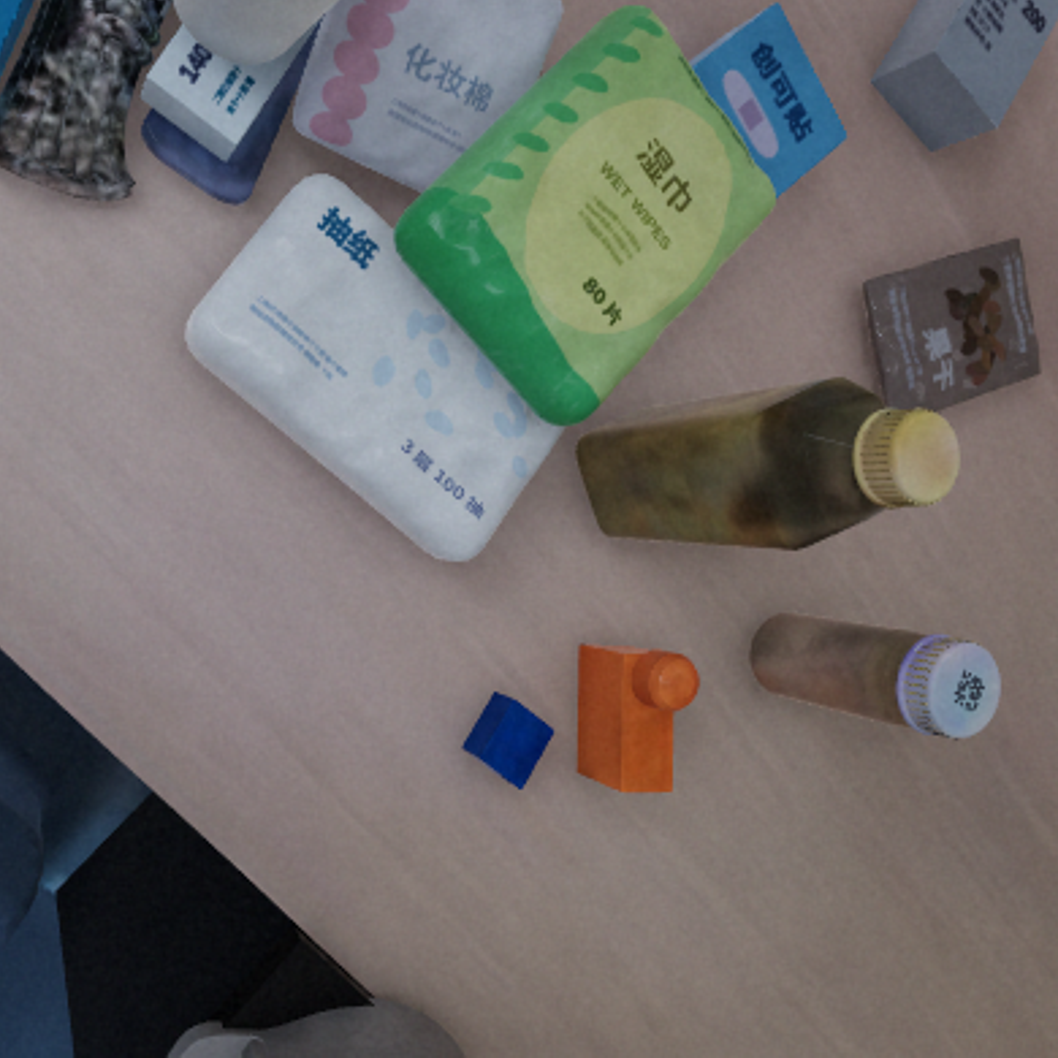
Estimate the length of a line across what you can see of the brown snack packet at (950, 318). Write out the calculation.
Physical size ≈ 7.9 cm
Edges: (936, 260), (970, 398)
Size in pixels = √((970 − 936)² + (398 − 260)²) = 142 px
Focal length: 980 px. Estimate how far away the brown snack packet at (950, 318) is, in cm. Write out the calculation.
Depth = focal length × physical size / size in pixels = 980 × 7.9 / 142 = 54.5 cm
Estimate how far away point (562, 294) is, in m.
0.376
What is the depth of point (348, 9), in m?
0.366
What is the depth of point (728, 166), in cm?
40.4
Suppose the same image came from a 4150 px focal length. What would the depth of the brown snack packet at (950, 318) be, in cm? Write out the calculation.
Depth = focal length × physical size / size in pixels = 4150 × 7.9 / 142 = 230.9 cm
